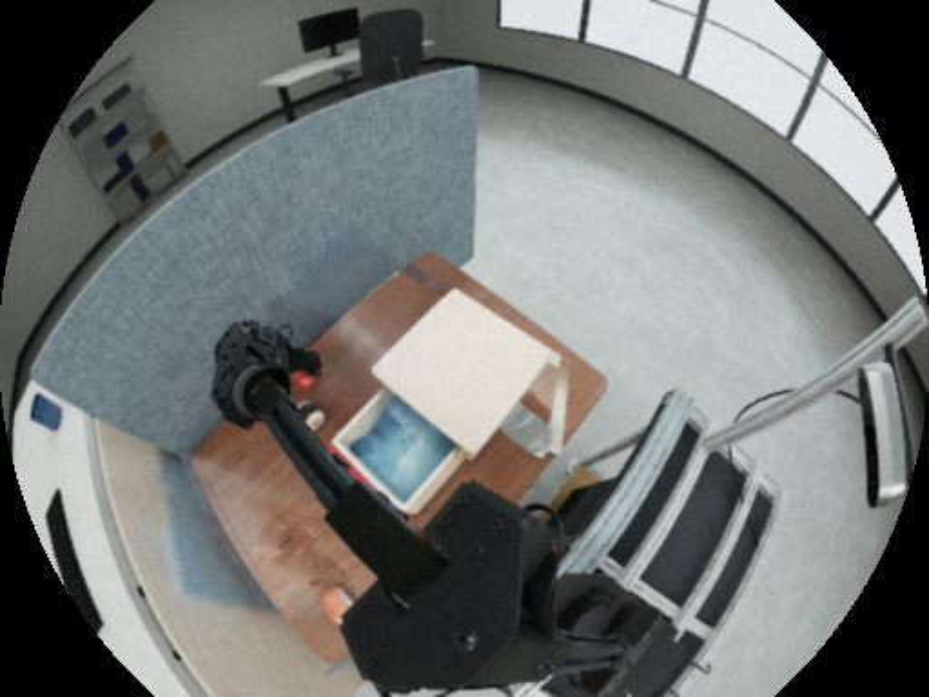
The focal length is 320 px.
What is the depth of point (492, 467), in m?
0.408
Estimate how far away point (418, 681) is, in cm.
6.6
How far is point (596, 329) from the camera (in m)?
1.329
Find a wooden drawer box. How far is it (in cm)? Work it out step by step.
Position in the image: (454, 383)
Edges: (415, 323), (513, 408)
Span in pixels = sqrt((513 - 415)^2 + (408 - 323)^2) = 130 px
Physical span ≈ 15.6 cm
Depth = focal length * physical span / span in pixels = 320 * 15.6 / 130 = 38.4 cm
